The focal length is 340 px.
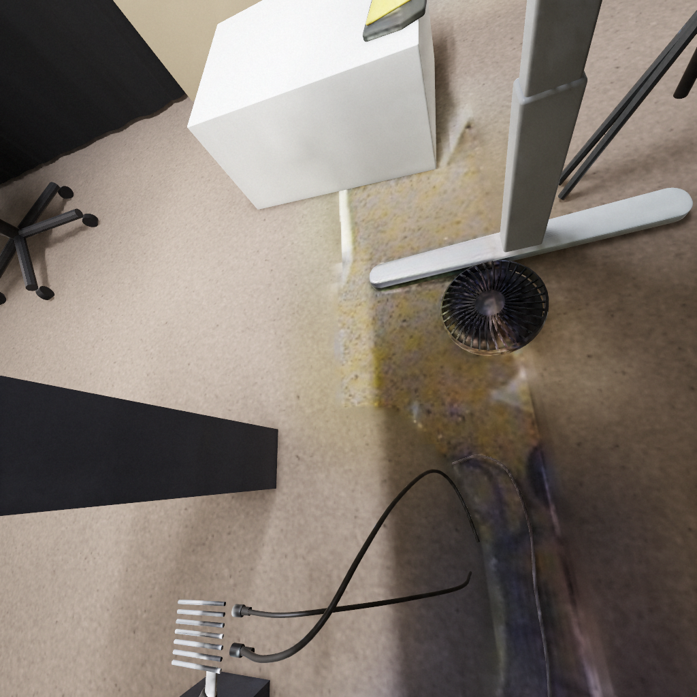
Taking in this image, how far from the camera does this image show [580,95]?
0.443m

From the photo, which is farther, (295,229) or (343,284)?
(295,229)

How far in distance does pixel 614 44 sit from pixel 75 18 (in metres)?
1.837

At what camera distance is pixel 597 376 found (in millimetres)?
654

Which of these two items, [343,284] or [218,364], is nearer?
[343,284]

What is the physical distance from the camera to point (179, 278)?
1.185m

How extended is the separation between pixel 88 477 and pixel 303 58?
0.947 m

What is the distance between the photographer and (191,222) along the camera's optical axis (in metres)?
1.263

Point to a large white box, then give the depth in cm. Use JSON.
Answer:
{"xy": [320, 67], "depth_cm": 75.3}

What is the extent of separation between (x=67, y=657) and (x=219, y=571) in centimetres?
49.8

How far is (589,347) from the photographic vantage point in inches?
26.56

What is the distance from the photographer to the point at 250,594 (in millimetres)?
752

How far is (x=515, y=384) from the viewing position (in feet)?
2.298

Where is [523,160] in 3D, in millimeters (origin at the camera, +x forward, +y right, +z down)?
(534, 278, -298)

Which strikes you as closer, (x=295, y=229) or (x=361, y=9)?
(x=361, y=9)

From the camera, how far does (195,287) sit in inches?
44.86

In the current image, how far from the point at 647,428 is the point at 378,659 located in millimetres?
654

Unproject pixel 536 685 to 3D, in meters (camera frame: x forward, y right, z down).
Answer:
(0.548, 0.306, 0.549)
